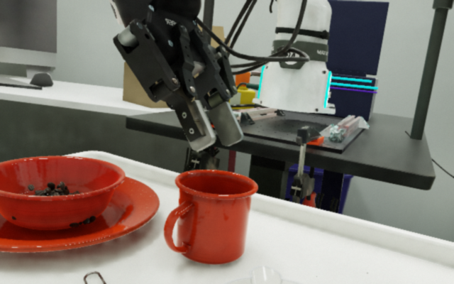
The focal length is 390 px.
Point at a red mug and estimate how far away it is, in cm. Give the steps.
Pixel: (219, 239)
Endpoints: (174, 208), (248, 224)
Apparent size = √((248 − 174)² + (224 − 208)²) = 76 px
True size ≈ 8.3 cm
Distance = focal length × true size ÷ apparent size = 390 × 8.3 ÷ 76 = 42.6 cm
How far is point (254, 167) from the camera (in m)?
0.808
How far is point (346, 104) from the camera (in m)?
1.235
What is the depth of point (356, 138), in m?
0.875
